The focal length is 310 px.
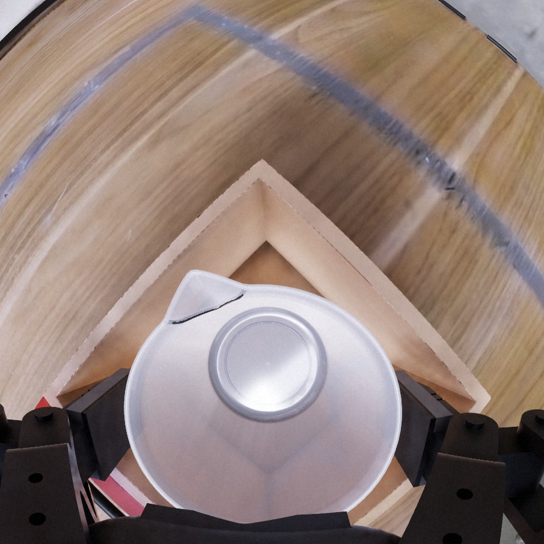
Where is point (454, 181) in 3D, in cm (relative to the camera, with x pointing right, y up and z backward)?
(12.7, 6.4, -18.1)

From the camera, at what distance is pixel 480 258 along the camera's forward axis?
175 millimetres

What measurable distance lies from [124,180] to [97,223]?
3.4 cm

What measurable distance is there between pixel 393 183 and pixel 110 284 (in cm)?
19.1

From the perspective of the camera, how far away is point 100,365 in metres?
0.10

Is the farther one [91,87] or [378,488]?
[91,87]

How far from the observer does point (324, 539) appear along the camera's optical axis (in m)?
0.03

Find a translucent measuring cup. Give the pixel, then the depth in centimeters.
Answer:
[226,351], 16.4 centimeters

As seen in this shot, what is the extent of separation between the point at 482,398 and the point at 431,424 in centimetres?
4.1

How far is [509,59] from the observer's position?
0.20m

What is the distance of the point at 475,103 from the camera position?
0.625 ft

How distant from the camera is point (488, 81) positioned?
0.19 m

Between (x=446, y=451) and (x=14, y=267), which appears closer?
(x=446, y=451)

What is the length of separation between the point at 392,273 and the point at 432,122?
4.84 inches

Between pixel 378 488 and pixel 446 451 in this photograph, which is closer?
pixel 446 451

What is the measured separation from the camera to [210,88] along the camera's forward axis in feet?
0.62

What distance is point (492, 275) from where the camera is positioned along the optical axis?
0.570 ft

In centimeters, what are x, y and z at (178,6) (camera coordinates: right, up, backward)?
(-8.9, 25.4, -20.5)
